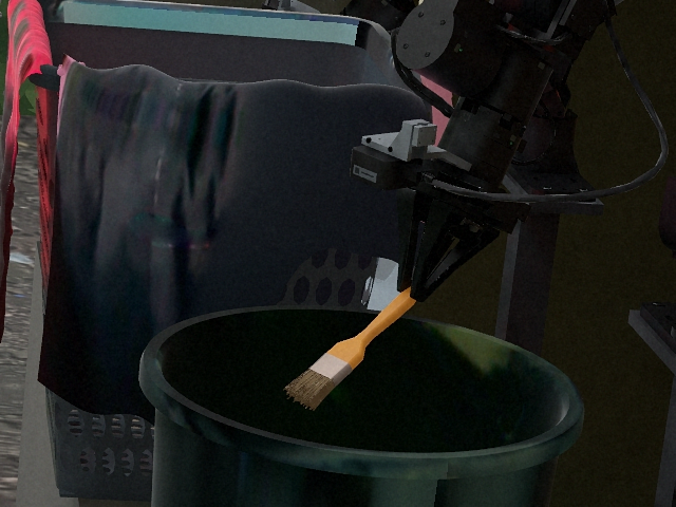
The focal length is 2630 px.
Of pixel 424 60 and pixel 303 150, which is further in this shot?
pixel 303 150

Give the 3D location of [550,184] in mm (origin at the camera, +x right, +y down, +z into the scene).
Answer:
(220, -72, 2725)

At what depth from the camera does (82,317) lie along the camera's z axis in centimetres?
214.5

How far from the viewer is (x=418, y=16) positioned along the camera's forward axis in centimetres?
198.3

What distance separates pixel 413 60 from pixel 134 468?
523 millimetres

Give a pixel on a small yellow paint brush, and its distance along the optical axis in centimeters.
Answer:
(331, 364), 199.2 centimeters

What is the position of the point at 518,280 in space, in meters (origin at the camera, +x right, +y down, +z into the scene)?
(0.192, 0.029, 2.808)

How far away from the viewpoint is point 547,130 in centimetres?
275.3

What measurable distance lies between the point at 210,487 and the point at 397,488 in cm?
14.0

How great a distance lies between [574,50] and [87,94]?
0.395 meters

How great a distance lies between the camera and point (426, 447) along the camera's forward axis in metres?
2.138

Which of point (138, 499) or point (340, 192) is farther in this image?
point (138, 499)

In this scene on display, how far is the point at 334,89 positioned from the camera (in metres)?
2.177

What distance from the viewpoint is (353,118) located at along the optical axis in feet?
7.035

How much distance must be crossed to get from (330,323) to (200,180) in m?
0.156

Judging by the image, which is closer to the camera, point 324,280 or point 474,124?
point 474,124

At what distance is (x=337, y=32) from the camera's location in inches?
98.02

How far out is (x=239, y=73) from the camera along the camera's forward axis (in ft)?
8.154
